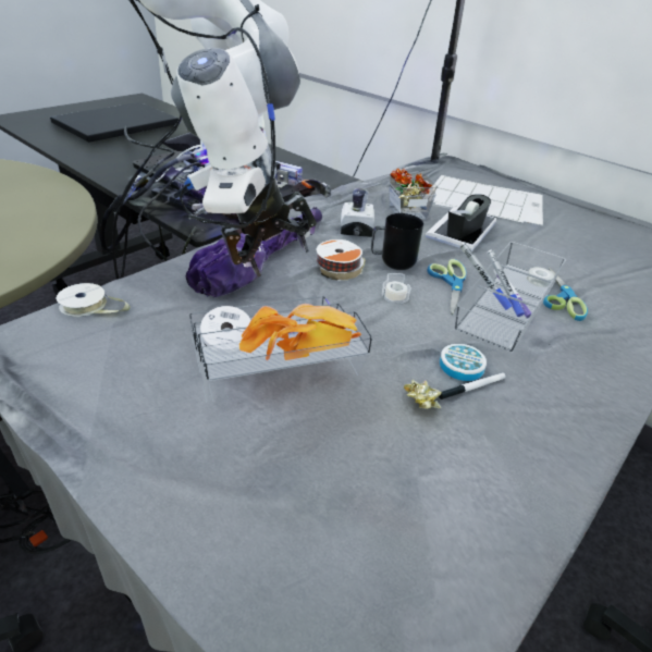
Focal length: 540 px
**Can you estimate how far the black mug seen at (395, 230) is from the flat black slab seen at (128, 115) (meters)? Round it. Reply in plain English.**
1.2 m or so.

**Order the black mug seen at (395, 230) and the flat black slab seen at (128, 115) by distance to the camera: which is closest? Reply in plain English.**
It looks like the black mug is nearer.

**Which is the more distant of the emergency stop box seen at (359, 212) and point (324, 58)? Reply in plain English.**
Point (324, 58) lies farther out.

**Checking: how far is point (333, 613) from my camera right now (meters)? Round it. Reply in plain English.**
Estimated at 0.6 m.

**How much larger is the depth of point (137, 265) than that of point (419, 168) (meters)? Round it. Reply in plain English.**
My estimate is 0.8 m.

